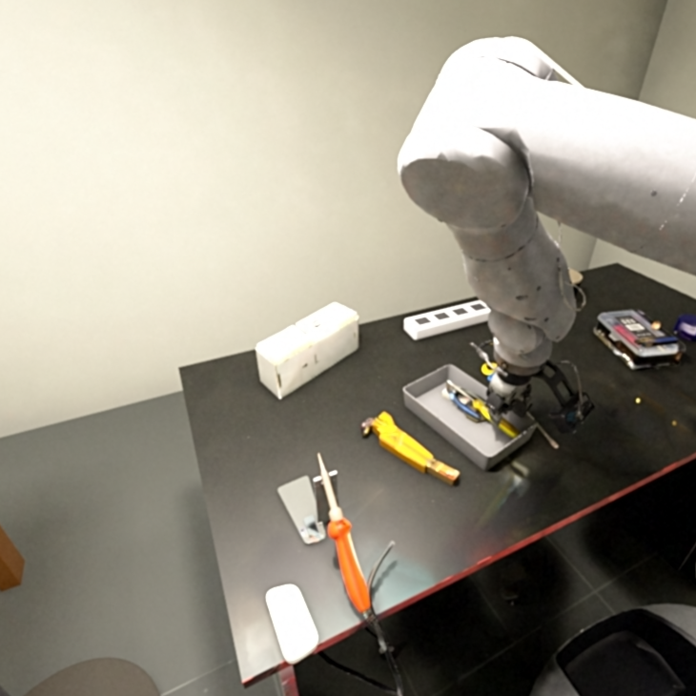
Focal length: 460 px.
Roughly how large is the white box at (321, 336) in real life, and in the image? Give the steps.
Real size: about 23.9 cm
Opposite edges: (260, 377), (356, 314)
Apparent size = sqrt((356 - 260)^2 + (377 - 314)^2) = 115 px
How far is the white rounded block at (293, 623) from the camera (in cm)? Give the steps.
Real size: about 8.2 cm
Opposite edges: (282, 586), (304, 656)
Apparent size = sqrt((304 - 282)^2 + (656 - 586)^2) = 73 px
Distance from the camera = focal length * real size / apparent size = 460 * 8.2 / 73 = 51.7 cm
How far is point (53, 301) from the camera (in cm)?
168.4
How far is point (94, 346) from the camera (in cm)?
183.2
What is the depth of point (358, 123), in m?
1.853
